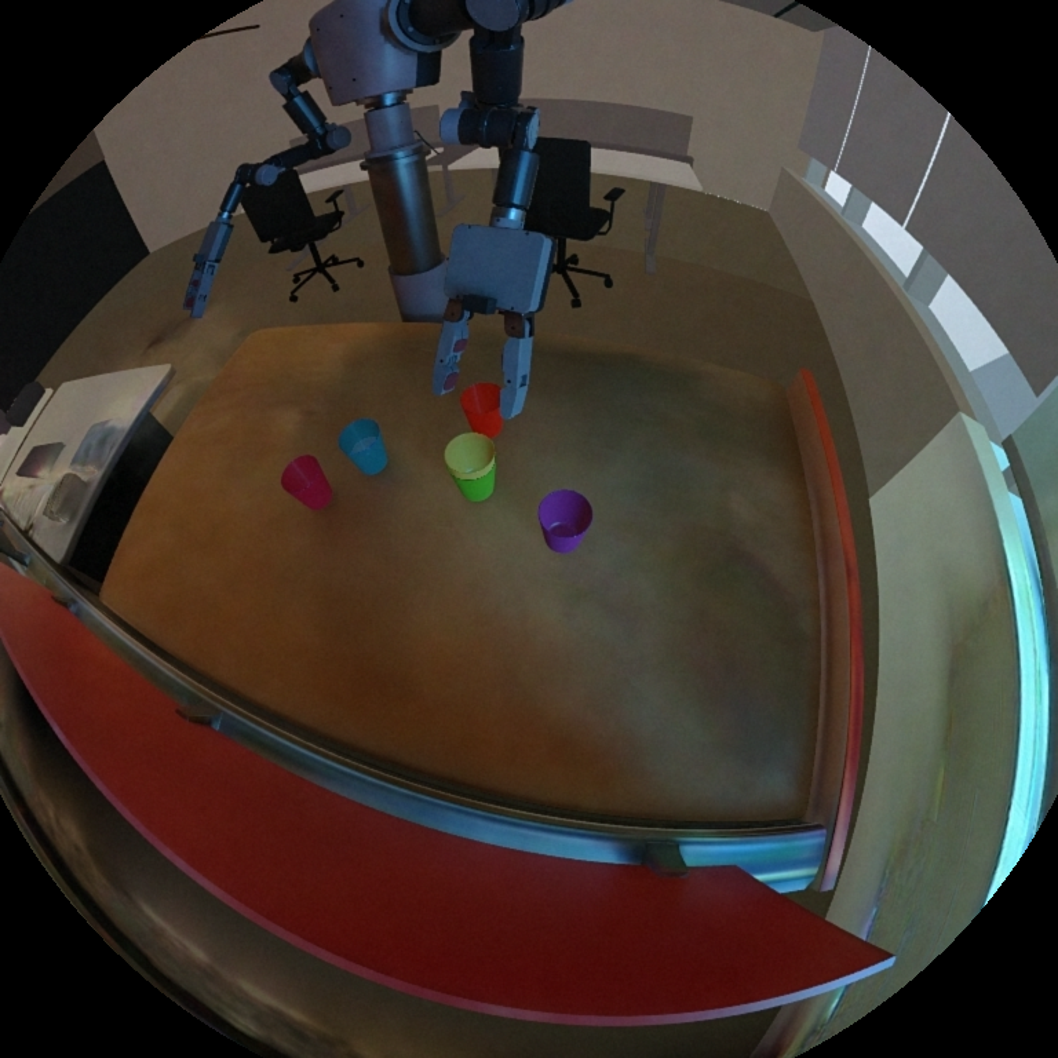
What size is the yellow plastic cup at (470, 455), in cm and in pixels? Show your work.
Actual size ~ 8.1 cm
Endpoints: (443, 455), (494, 455)
Size in the image = 494 - 443 = 51 px
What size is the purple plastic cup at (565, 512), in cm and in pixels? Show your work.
Actual size ~ 9.7 cm
Endpoints: (565, 489), (565, 553)
Size in the image = 553 - 489 = 64 px
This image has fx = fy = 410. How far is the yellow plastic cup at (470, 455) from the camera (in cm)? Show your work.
Distance = focal length * actual size / size in the image = 410 * 8.1 / 51 = 65.1 cm
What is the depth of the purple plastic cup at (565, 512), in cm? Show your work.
Distance = focal length * actual size / size in the image = 410 * 9.7 / 64 = 62.1 cm
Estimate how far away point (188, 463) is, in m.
0.76
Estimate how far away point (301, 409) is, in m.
0.80
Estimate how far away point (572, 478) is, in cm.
70.1
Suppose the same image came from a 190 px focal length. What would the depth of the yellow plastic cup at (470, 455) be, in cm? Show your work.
Distance = focal length * actual size / size in the image = 190 * 8.1 / 51 = 30.2 cm
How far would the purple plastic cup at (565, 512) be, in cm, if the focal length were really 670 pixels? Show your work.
Distance = focal length * actual size / size in the image = 670 * 9.7 / 64 = 101.5 cm
